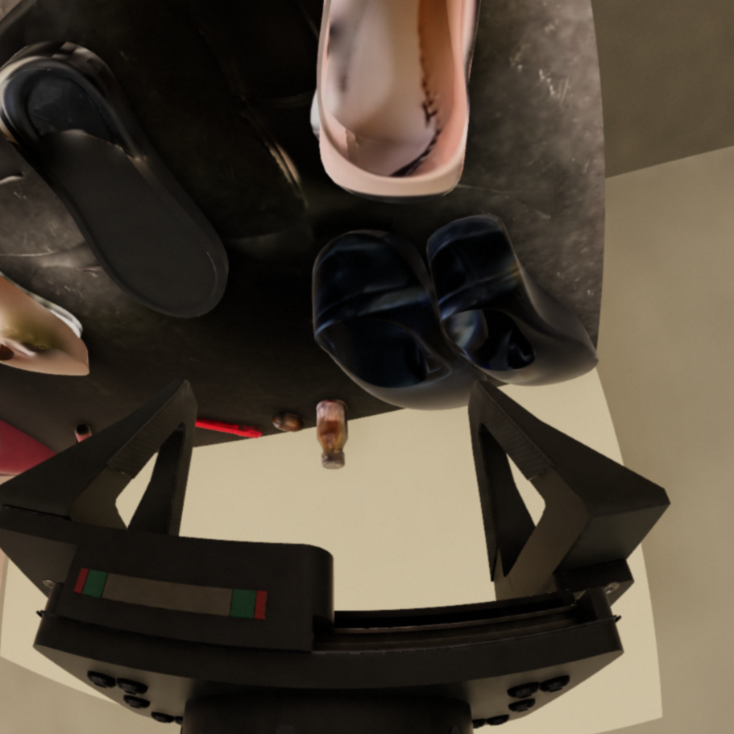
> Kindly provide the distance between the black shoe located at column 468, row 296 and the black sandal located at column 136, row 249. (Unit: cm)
Roughly 23.5 cm
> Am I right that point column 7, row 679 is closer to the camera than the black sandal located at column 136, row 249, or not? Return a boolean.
False
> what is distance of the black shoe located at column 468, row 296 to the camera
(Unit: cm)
Roughly 30.7 cm
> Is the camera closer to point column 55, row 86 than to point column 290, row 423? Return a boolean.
True
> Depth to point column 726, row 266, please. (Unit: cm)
Roughly 68.6 cm
